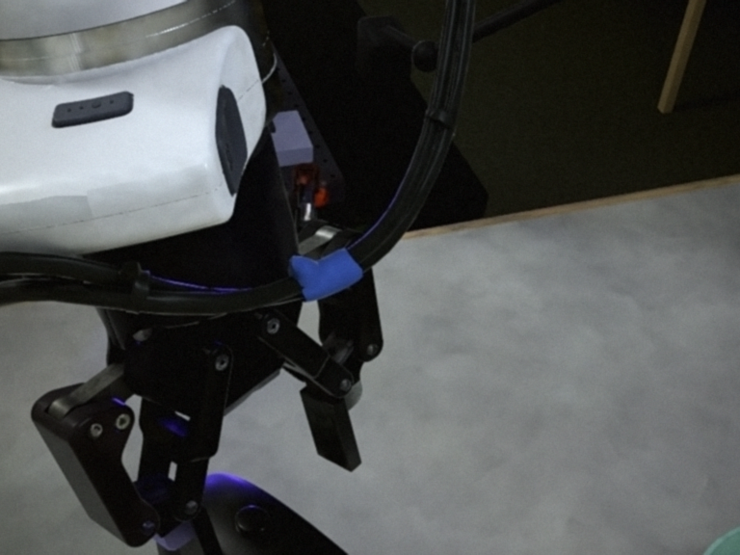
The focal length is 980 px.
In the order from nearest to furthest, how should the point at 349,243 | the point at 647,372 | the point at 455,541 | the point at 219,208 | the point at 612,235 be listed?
1. the point at 219,208
2. the point at 349,243
3. the point at 455,541
4. the point at 647,372
5. the point at 612,235

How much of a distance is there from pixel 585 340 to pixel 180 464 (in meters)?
0.528

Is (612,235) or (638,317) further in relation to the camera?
(612,235)

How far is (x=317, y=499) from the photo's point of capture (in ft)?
2.282

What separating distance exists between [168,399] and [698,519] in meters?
0.485

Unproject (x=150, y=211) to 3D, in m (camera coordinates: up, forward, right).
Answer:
(0.016, 0.244, -0.054)

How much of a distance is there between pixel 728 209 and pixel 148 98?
2.666 ft

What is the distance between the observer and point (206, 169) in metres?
0.242

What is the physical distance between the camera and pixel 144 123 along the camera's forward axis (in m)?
0.253

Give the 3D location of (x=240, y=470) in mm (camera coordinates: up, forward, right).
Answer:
(-139, 710, -93)

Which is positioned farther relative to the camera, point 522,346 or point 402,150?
point 402,150

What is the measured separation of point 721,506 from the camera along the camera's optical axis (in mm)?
706

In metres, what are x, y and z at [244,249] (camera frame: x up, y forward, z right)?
(0.009, 0.316, -0.040)

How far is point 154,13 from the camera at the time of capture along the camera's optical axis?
0.875ft

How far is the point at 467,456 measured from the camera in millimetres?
729

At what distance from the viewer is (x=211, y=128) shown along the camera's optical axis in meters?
0.250

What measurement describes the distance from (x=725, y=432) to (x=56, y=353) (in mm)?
528

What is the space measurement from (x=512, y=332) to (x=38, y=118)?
0.605 meters

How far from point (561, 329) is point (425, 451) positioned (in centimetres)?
17.8

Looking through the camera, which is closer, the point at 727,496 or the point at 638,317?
the point at 727,496

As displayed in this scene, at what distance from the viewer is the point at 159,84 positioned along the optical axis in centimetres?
26.4

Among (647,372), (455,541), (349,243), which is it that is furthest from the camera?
(647,372)

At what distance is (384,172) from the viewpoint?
1.013m
